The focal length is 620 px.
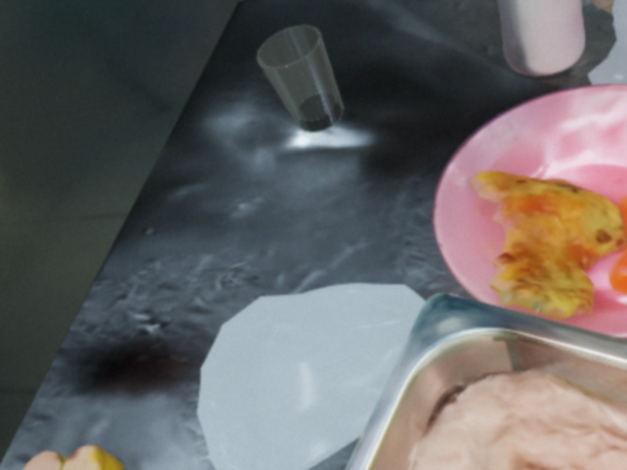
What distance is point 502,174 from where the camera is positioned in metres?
0.46

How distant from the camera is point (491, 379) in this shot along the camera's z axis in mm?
367

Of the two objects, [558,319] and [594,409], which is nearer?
[594,409]

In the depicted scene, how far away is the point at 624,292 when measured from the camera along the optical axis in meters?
0.40

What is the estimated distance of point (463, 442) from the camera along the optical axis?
336mm

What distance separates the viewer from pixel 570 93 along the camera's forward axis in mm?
483

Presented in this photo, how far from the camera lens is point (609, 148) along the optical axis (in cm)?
47.1

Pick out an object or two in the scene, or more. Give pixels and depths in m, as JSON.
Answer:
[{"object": "fried fritter", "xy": [582, 220], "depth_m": 0.425}]

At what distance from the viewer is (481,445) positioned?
0.34 m

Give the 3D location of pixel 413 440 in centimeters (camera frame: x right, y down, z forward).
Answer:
(5.8, 11.7, 35.7)

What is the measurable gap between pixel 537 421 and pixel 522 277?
0.10 m

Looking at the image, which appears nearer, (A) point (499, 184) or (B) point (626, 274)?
(B) point (626, 274)

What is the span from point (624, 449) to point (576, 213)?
0.17 m

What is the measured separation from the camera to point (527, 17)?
1.715 ft

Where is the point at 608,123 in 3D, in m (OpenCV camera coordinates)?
(0.232, -0.087, 0.471)

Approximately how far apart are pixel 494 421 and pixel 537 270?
0.361 feet

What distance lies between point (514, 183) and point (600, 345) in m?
0.16
